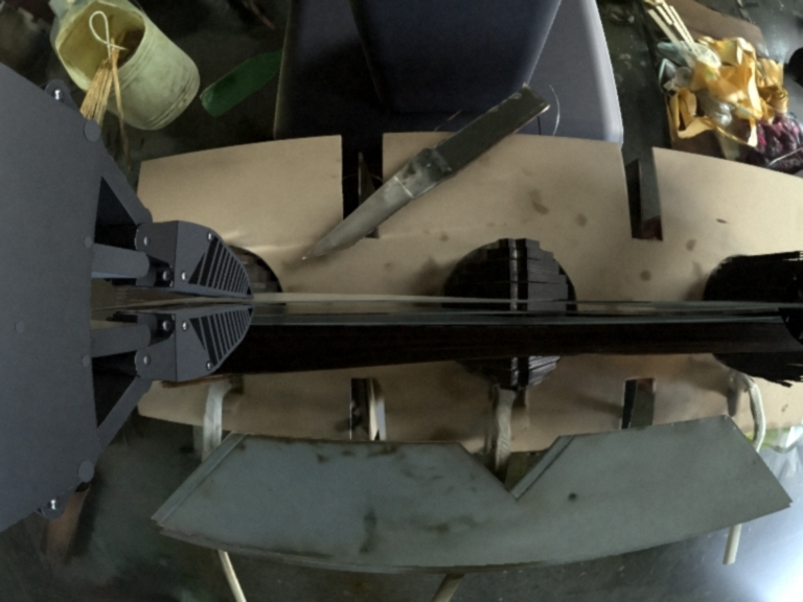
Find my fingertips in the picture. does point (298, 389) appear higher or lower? lower
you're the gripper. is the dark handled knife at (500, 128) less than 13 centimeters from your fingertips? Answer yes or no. no
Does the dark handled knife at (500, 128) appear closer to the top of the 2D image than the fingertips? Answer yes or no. yes
